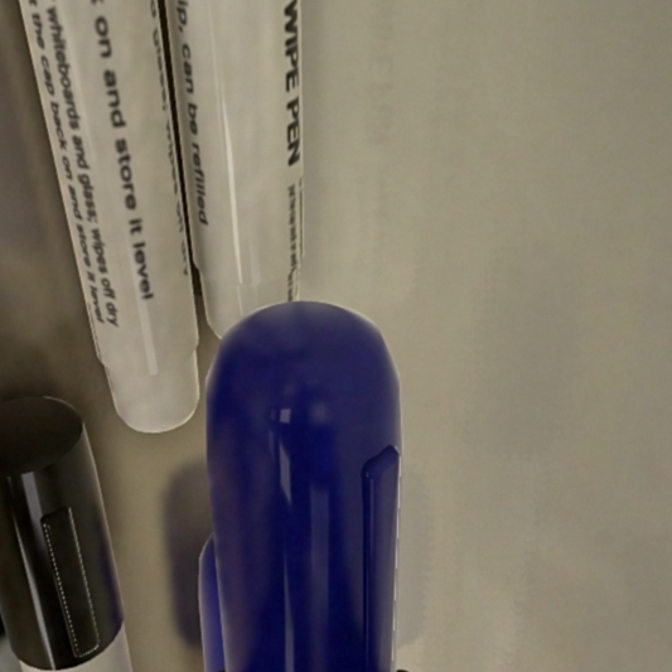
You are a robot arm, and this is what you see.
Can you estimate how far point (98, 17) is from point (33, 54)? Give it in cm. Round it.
About 1 cm
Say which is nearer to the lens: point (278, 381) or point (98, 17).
Point (278, 381)
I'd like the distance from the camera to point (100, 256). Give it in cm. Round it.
About 11 cm
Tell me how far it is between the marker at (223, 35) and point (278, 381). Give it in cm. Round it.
About 5 cm
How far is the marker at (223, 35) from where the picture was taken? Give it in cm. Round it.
About 10 cm
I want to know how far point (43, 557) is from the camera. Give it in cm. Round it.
About 12 cm
